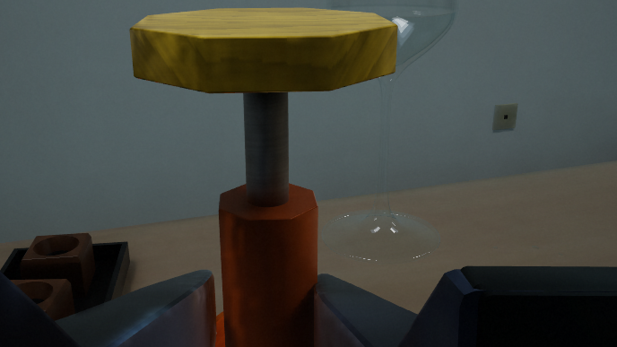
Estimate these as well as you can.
Give the depth of the surface at (x=447, y=214) relative to the camera. Don't use digits.
Four hundred thirty-three millimetres.
quick check: the surface at (x=245, y=338) or the surface at (x=135, y=271) closer to cam?
The surface at (x=245, y=338).
how far away is the surface at (x=157, y=274) from the camera in this shot
Don't use digits.
Three hundred fifty-four millimetres.
Which has more distance from the camera: the surface at (x=161, y=57) or the surface at (x=522, y=197)?
The surface at (x=522, y=197).
depth of the surface at (x=554, y=261)
Don't use digits.
Three hundred sixty-nine millimetres.
Quick check: how far is the surface at (x=447, y=214) from the surface at (x=554, y=261)? Don't use digits.
Eighty-four millimetres.
